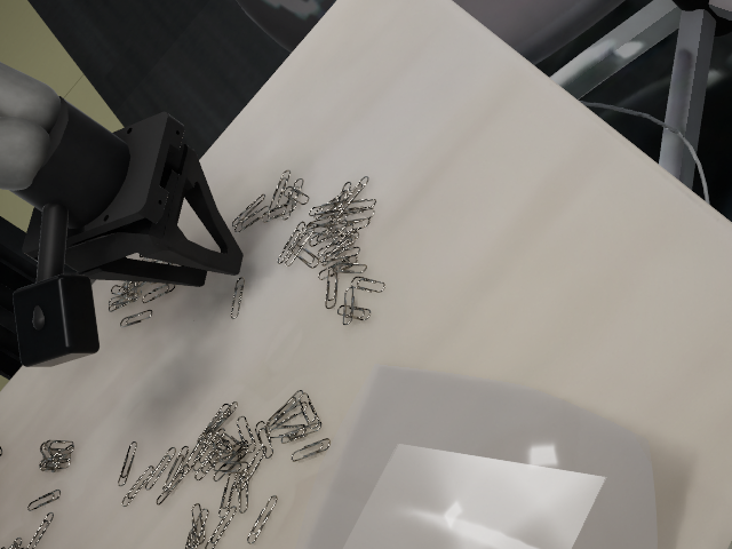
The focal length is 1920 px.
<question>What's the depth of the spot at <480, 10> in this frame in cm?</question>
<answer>152.4 cm.</answer>
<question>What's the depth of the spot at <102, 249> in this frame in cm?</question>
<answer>104.7 cm.</answer>
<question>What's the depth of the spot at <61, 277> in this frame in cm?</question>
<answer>98.9 cm.</answer>
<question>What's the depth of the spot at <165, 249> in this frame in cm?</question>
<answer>103.1 cm.</answer>
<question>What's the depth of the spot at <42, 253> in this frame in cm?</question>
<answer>100.8 cm.</answer>
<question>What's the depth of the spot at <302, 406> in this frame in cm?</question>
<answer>102.2 cm.</answer>
